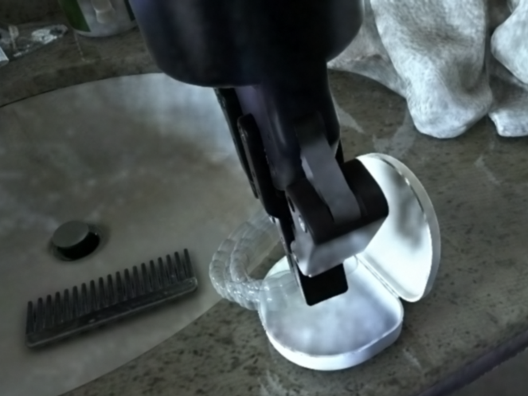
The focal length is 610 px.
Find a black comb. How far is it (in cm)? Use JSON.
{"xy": [44, 333], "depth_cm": 52.3}
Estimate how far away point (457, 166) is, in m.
0.421
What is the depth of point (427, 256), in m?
0.307
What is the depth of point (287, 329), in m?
0.341
